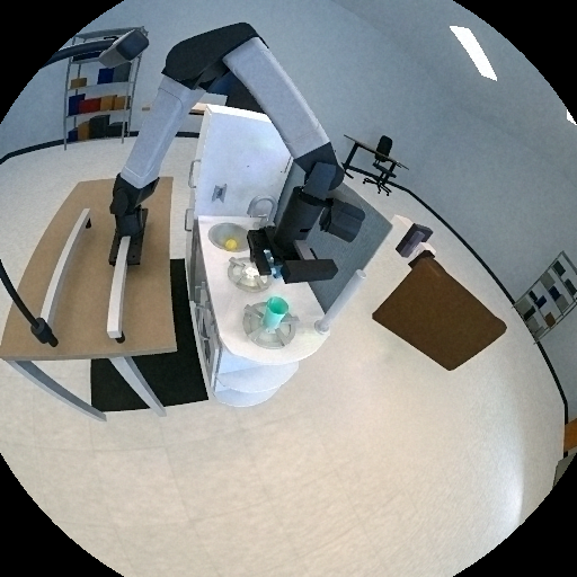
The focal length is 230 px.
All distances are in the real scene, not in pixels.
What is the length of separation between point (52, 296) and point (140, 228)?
0.236 meters

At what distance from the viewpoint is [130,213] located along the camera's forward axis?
36.4cm

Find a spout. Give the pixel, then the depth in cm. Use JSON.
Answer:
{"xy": [274, 206], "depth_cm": 69.8}

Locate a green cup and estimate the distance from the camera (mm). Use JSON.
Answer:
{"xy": [273, 309], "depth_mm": 531}

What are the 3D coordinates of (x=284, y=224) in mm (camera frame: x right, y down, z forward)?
(-6, -104, 364)

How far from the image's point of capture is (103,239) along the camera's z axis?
41.8cm

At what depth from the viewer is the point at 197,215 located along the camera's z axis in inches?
29.62

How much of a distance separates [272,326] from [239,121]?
59.7 centimetres

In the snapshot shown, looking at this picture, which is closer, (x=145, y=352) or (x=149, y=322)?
(x=145, y=352)

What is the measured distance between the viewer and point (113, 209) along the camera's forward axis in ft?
1.081

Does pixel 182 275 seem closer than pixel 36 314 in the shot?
No

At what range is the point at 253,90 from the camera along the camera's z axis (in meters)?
0.214

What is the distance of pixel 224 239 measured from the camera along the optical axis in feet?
2.578

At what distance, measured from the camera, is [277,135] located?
0.626m

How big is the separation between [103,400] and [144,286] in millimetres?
670

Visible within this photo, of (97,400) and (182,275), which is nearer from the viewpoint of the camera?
(97,400)

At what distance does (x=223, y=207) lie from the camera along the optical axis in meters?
0.772

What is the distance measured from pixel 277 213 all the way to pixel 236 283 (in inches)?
15.47

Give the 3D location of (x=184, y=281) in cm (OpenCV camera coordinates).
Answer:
(-56.5, -4.0, 115.2)
